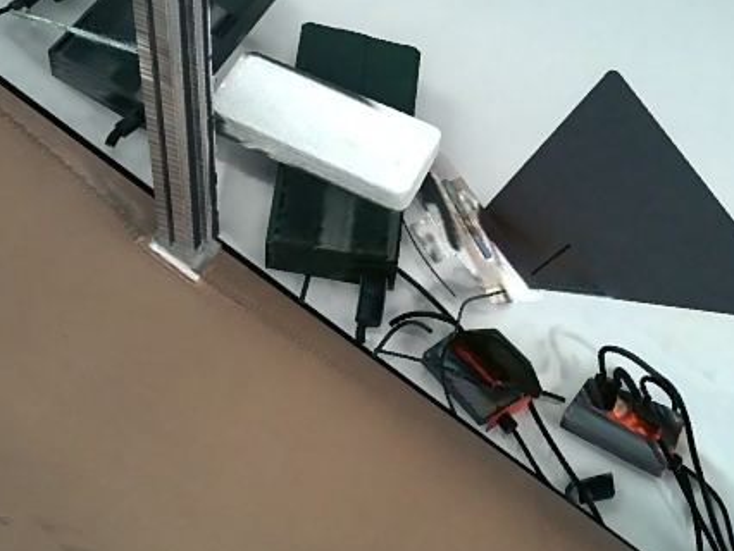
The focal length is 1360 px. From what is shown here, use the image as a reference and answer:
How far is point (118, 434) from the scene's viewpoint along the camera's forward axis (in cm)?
120.0

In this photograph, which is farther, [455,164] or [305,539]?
[455,164]

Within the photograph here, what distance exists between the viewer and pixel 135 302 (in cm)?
127.8

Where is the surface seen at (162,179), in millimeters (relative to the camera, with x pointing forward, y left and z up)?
(1215, 182, 85)

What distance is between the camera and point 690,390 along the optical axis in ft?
4.219

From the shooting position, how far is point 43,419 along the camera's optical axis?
3.947 ft

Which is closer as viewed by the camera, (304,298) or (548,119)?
(304,298)

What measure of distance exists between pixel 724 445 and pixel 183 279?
0.529 metres

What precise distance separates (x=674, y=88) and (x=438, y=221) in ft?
1.095

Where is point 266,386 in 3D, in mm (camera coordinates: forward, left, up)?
(1239, 92, -101)

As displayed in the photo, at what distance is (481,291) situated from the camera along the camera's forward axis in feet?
4.361

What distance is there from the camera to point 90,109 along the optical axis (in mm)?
1418

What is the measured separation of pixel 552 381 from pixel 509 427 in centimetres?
7.8

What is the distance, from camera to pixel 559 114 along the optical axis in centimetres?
146.5

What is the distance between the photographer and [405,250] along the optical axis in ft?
4.428

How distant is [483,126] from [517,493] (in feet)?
1.412

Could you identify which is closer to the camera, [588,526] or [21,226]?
[588,526]

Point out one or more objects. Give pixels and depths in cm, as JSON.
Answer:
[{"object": "power supply", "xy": [369, 241], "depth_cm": 128.6}, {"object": "white rectangular box", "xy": [335, 147], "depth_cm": 131.0}]
